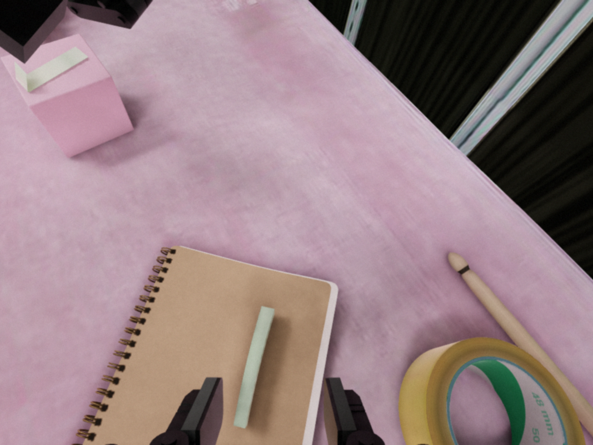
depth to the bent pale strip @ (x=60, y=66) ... 28.4 centimeters
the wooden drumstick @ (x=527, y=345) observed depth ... 27.7 centimeters
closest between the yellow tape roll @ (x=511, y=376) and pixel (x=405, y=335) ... the yellow tape roll @ (x=511, y=376)
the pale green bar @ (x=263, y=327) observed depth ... 23.6 centimeters
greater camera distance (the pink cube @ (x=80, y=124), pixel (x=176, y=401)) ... the pink cube @ (x=80, y=124)
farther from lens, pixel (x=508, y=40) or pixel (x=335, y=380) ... pixel (x=508, y=40)
